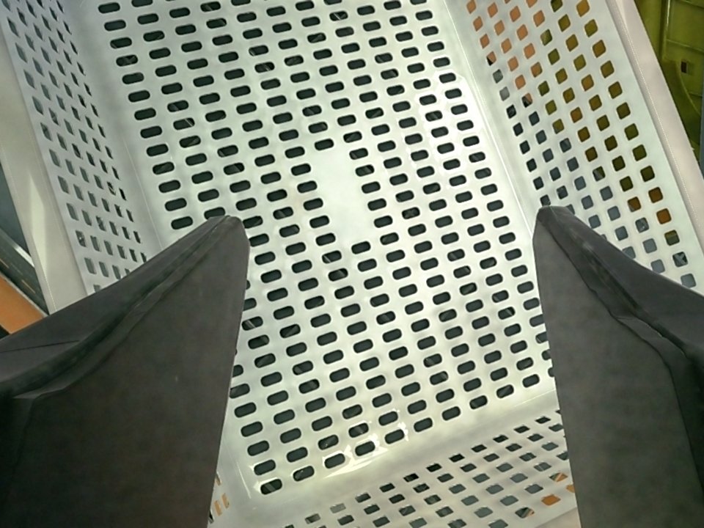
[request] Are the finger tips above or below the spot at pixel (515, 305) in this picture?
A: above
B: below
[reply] A
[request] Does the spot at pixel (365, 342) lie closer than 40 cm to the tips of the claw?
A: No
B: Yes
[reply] B
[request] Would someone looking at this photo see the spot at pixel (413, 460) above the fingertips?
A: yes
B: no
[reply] B
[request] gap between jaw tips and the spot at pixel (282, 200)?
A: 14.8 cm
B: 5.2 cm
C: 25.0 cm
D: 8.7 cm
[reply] C
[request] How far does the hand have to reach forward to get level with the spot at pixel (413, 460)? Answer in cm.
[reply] 2.5 cm.
